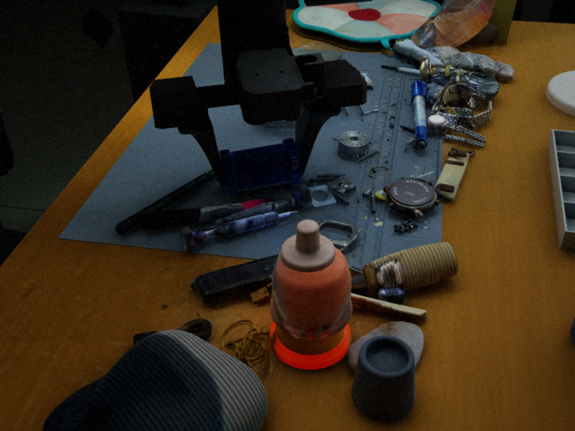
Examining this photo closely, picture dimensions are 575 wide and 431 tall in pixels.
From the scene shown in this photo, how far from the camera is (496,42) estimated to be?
34.46 inches

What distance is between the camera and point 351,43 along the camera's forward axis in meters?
0.896

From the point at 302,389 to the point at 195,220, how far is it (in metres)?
0.199

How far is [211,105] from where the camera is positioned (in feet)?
1.859

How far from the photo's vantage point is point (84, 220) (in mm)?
585

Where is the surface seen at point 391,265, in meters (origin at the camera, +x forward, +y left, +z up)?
(0.490, -0.079, -0.038)

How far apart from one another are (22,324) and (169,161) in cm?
23.6

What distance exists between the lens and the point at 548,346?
45.5cm

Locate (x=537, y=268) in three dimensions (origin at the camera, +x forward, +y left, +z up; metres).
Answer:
(0.520, -0.201, -0.042)

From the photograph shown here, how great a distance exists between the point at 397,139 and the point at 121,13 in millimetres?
569

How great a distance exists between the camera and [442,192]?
23.39 inches

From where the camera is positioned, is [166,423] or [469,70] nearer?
[166,423]

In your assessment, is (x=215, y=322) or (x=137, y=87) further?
(x=137, y=87)

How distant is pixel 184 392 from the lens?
38.0 centimetres

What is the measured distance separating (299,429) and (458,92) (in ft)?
1.472

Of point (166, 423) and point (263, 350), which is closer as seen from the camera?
point (166, 423)

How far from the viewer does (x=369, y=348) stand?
16.08 inches
